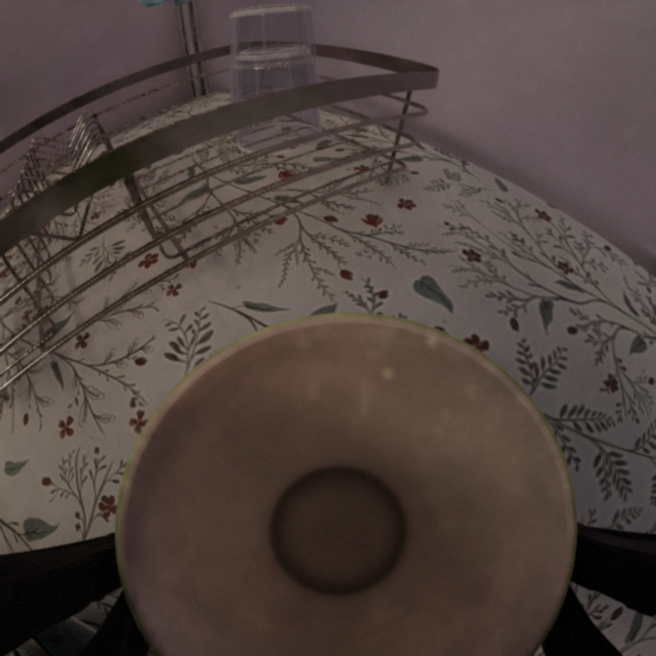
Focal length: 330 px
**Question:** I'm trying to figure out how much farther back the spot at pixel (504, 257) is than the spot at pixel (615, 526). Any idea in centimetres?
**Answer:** Roughly 11.6 cm.

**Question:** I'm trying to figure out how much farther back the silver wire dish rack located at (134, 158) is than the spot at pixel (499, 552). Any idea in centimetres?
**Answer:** Roughly 5.0 cm.

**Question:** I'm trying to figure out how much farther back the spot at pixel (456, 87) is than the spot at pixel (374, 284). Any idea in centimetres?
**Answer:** Roughly 8.1 cm.

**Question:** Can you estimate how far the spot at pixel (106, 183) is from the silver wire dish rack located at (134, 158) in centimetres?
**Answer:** approx 1.6 cm

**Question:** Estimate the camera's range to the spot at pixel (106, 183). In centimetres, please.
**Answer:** The camera is 10.6 cm from the spot at pixel (106, 183).

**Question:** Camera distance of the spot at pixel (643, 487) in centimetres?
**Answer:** Close to 12.1 cm.

